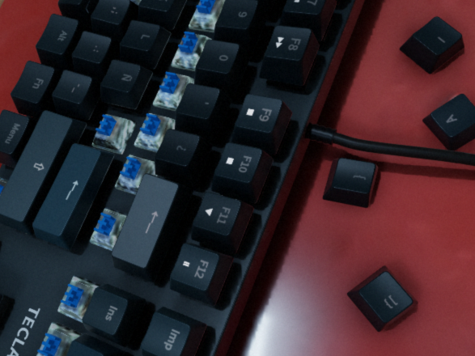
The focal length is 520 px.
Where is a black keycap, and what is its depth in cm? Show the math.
Pixel: (358, 174)
Endpoints: (328, 176), (373, 187)
Size in the image = sqrt((373 - 328)^2 + (187 - 176)^2) = 46 px
Real size: about 1.8 cm
Distance from the camera = focal length * real size / size in the image = 520 * 1.8 / 46 = 20.3 cm
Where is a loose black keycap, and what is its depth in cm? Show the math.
Pixel: (463, 127)
Endpoints: (443, 104), (469, 142)
Size in the image = sqrt((469 - 443)^2 + (142 - 104)^2) = 46 px
Real size: about 1.8 cm
Distance from the camera = focal length * real size / size in the image = 520 * 1.8 / 46 = 20.3 cm
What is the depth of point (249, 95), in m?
0.184
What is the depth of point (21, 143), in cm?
21.6
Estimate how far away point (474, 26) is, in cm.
21.4
